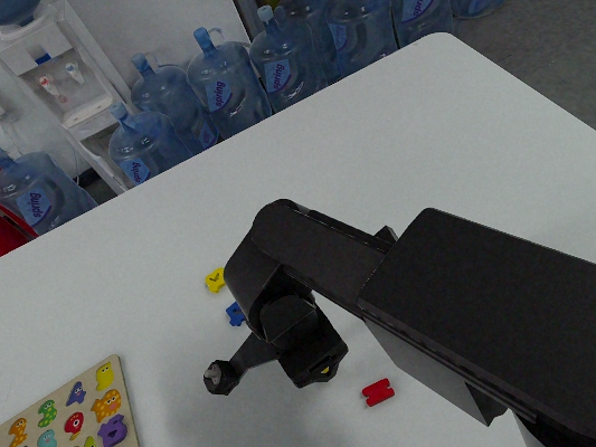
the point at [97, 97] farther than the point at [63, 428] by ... 1.39 metres
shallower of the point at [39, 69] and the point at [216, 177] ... The point at [216, 177]
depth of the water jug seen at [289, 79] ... 2.02 metres
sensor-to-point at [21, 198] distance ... 1.96 metres
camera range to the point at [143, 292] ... 0.76 metres
